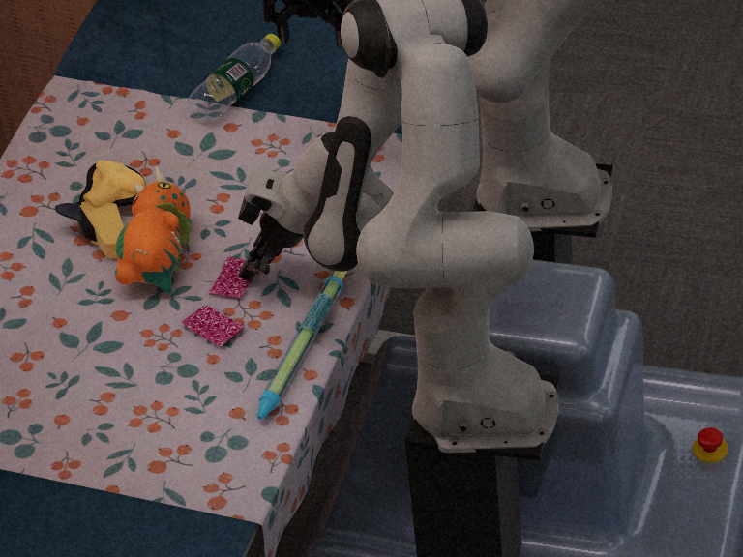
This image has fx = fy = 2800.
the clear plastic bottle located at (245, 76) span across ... 0.06 m
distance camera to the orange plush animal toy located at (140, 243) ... 4.51 m
